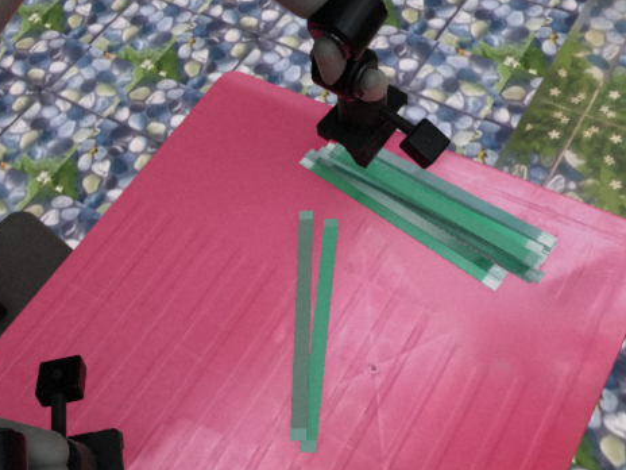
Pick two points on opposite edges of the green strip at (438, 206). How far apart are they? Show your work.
Actual size ≈ 29.5 cm
Endpoints: (334, 148), (536, 261)
Apparent size = √((536 - 334)² + (261 - 148)²) = 231 px
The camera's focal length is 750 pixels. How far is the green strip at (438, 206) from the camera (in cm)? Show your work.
Depth = focal length × actual size / apparent size = 750 × 29.5 / 231 = 95.8 cm
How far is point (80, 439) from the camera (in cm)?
70.2
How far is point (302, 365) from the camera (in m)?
0.85
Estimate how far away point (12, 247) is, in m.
1.37
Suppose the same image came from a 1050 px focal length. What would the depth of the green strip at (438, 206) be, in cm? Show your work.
Depth = focal length × actual size / apparent size = 1050 × 29.5 / 231 = 134.1 cm
